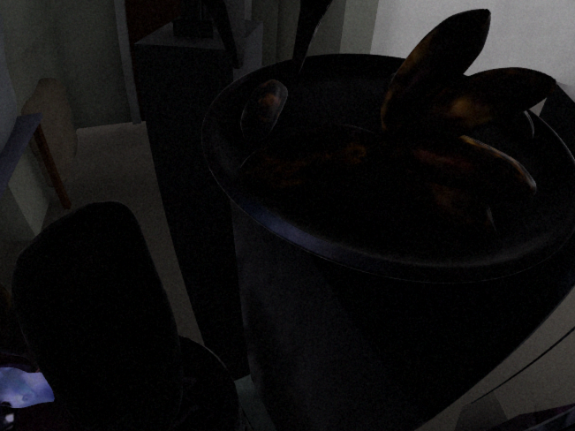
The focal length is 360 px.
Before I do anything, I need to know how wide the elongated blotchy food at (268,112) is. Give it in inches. Something like 1.0 inches.
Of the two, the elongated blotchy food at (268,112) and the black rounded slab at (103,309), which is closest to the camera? The elongated blotchy food is the nearer one.
